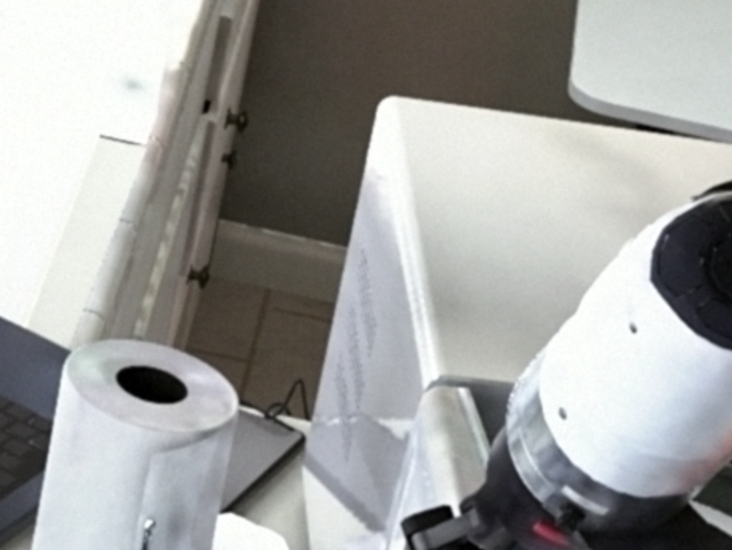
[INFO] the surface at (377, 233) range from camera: 2.0 meters
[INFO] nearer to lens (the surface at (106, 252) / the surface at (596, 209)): the surface at (596, 209)
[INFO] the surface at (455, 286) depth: 1.9 meters
